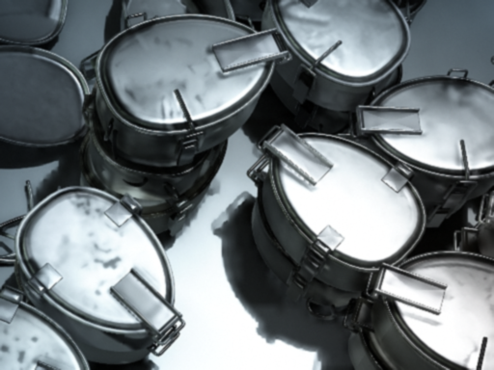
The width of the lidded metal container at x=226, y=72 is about 0.149 m.
